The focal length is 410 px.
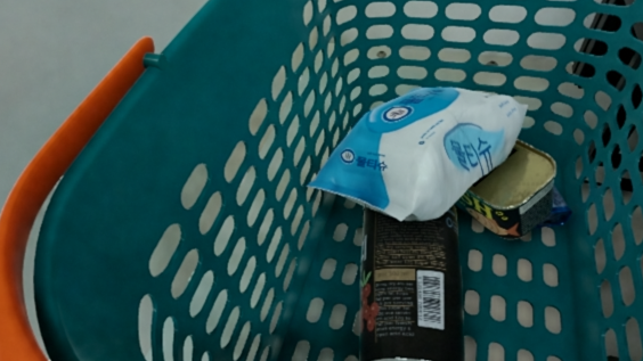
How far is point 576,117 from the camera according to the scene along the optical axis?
0.357 meters

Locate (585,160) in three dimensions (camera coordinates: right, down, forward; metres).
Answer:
(0.213, -0.015, 0.338)

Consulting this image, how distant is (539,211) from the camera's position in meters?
0.302

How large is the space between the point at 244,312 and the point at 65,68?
15.1cm

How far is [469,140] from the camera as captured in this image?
26.8cm

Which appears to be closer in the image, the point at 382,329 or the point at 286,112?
the point at 382,329

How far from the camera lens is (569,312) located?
0.287 m

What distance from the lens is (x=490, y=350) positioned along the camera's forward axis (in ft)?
0.901

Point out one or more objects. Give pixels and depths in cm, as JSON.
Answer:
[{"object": "black cylindrical container", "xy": [420, 346], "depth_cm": 21.3}, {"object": "teal basket", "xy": [108, 200], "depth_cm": 13.3}]

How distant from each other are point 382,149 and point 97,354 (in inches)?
7.28

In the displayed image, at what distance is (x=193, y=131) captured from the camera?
0.173m

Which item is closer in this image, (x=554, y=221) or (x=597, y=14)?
(x=554, y=221)

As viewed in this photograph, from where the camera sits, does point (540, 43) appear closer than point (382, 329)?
No

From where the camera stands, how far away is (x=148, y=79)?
0.148 meters

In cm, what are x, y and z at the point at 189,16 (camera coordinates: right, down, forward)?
(-8.9, -10.9, 28.1)

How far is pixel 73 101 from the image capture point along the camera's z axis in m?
0.199

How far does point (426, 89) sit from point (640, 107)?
14.1cm

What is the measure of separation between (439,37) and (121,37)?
255 mm
